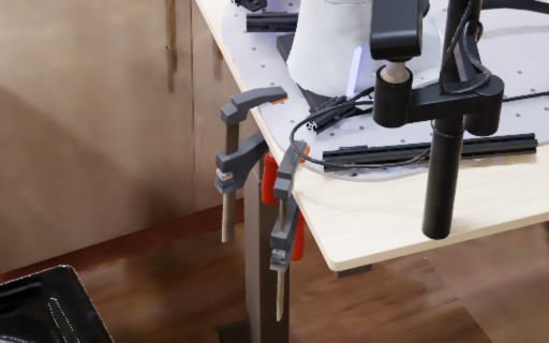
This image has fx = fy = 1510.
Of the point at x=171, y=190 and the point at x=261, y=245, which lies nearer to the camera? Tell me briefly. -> The point at x=261, y=245, by the look of it.
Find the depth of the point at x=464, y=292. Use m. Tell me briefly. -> Close to 2.98 m.
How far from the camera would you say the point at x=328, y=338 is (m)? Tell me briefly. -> About 2.88 m from the camera.
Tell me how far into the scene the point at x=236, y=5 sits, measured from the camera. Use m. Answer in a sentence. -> The point at x=236, y=5 sits about 2.12 m away.
